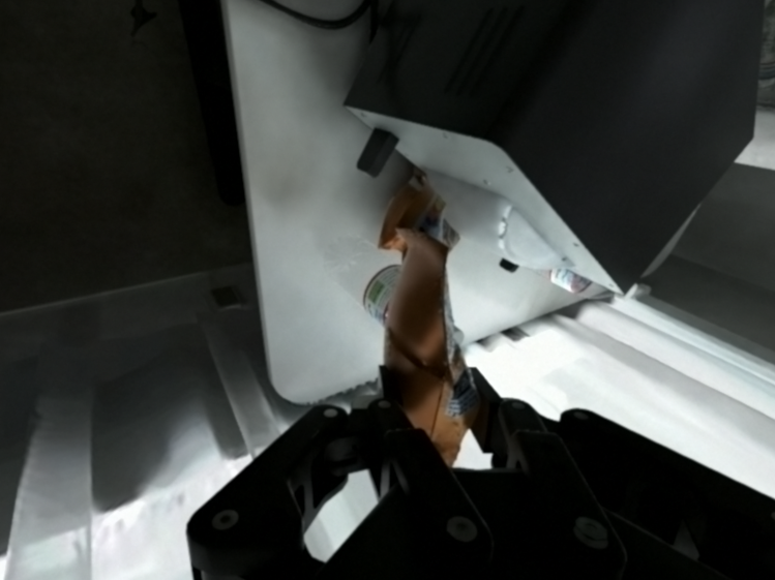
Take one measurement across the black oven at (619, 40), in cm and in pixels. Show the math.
True size: about 30.0 cm
Edges: (383, 20), (761, 52)
Size in the image = sqrt((761 - 383)^2 + (52 - 20)^2) = 379 px
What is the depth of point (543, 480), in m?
0.082
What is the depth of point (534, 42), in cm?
19.4
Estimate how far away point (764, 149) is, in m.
0.642
